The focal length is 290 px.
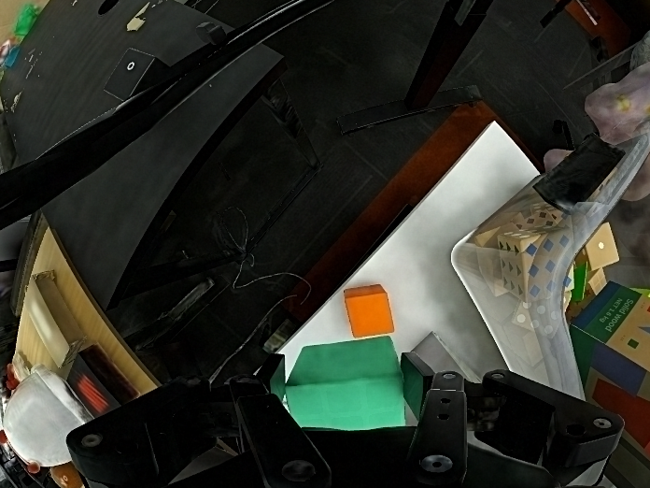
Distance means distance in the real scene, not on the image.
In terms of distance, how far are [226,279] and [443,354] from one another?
3.155ft

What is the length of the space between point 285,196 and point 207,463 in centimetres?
90.9

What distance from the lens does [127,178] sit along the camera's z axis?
0.364 metres

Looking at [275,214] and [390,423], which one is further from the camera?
[275,214]

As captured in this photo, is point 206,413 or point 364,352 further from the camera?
point 364,352

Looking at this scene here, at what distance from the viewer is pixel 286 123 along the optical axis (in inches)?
20.96

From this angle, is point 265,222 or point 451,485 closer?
point 451,485

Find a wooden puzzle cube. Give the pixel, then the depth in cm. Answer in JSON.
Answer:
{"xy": [512, 240], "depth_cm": 20.7}

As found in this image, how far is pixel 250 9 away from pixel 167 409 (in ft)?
5.280

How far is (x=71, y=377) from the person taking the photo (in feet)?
1.048

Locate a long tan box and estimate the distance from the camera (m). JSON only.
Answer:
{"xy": [53, 320], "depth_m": 0.321}

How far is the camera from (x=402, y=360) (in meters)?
0.131

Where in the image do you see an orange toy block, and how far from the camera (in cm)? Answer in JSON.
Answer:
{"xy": [367, 317], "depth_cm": 35.3}

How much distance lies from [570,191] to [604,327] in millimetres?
158

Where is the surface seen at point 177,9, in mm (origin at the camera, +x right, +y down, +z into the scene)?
(-263, -422, 342)

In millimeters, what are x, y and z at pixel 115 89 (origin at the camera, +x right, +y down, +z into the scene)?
(-293, -219, 283)

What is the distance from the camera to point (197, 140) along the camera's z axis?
0.351 m

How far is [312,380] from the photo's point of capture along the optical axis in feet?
0.425

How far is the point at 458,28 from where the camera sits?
43.8 cm

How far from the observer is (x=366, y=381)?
0.124 meters
